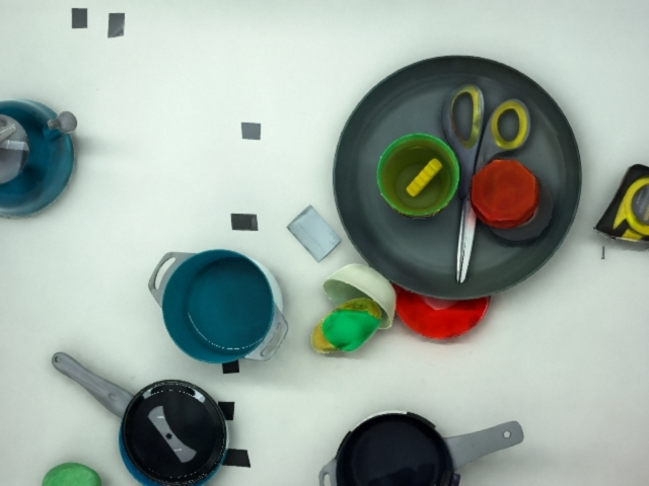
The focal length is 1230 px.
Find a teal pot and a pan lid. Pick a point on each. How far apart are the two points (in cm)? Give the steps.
Teal pot: pixel (204, 312), depth ≈ 130.3 cm
Pan lid: pixel (176, 422), depth ≈ 126.5 cm
Offset across the image ≈ 11.4 cm
Depth offset = 130.3 - 126.5 = 3.8 cm
Total distance = sqrt(offset across the image^2 + depth offset^2) = sqrt(11.4^2 + 3.8^2) = 12.0 cm
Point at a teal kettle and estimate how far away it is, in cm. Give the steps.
Location: (58, 154)
Opposite edges: (38, 102), (38, 211)
Apparent span = 211 - 102 = 109 px
True span ≈ 11.7 cm
Distance from the camera = focal length * true span / apparent span = 1230 * 11.7 / 109 = 132.0 cm
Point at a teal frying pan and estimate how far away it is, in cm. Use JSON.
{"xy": [98, 387], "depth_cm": 128.9}
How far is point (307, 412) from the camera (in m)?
1.287
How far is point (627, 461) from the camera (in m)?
1.246
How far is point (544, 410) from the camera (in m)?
1.258
